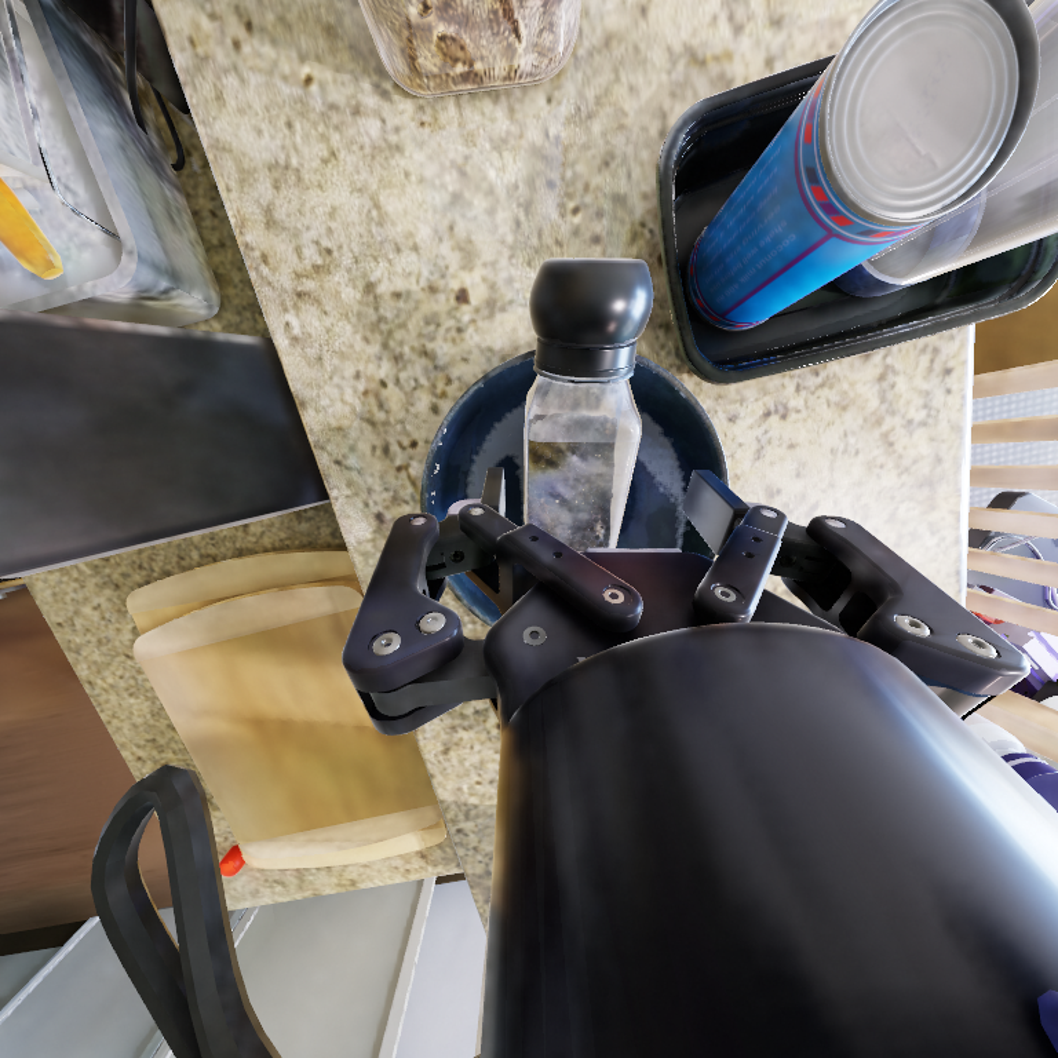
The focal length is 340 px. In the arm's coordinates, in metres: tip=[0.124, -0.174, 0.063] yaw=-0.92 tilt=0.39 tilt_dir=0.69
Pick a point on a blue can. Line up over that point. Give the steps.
Blue can: at (857, 179)
Going straight down, the gripper lands at: (581, 472)
Error right in the picture ≈ 0.089 m
Error up in the picture ≈ 0.111 m
Picture right, in the arm's axes = (cos(yaw), sin(yaw)) = (cos(-0.92), sin(-0.92)) = (0.606, -0.796)
Picture up, in the arm's axes = (-sin(yaw), cos(yaw)) = (0.796, 0.606)
Move = error right × picture right + error up × picture up = 0.089 × (0.606, -0.796) + 0.111 × (0.796, 0.606) = (0.142, -0.004) m
New position = tip + move = (0.124, -0.174) + (0.142, -0.004) = (0.266, -0.178) m
Distance to move = √(0.142² + (-0.004)²) = 0.142 m
Lined up already (within 0.02 m)? 0.142 ≥ 0.02, so no
